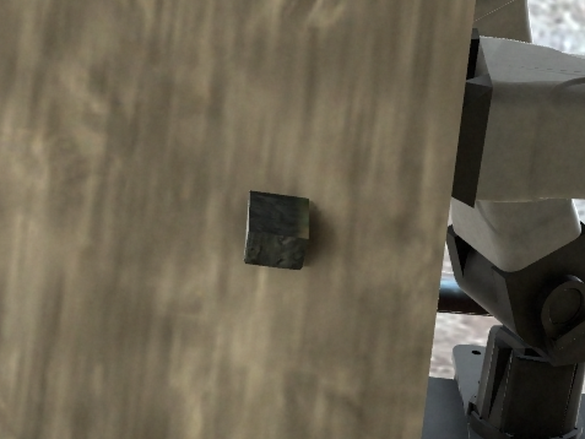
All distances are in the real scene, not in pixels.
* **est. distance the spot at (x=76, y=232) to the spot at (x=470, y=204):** 0.2 meters
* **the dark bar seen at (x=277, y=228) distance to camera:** 1.5 meters
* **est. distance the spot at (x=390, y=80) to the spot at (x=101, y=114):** 0.1 meters
